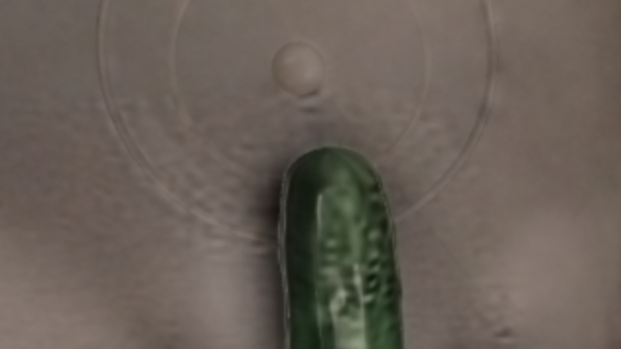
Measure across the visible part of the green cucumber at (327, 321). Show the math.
Physical size ≈ 1.8 cm
Opposite edges: (286, 325), (402, 316)
Size in the image = sqrt((402 - 286)^2 + (325 - 316)^2) = 116 px
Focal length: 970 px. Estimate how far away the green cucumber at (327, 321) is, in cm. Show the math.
Depth = focal length * physical size / size in the image = 970 * 1.8 / 116 = 15.1 cm
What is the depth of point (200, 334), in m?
0.168
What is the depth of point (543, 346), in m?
0.171
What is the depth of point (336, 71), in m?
0.146
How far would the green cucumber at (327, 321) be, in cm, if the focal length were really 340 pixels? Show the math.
Depth = focal length * physical size / size in the image = 340 * 1.8 / 116 = 5.3 cm
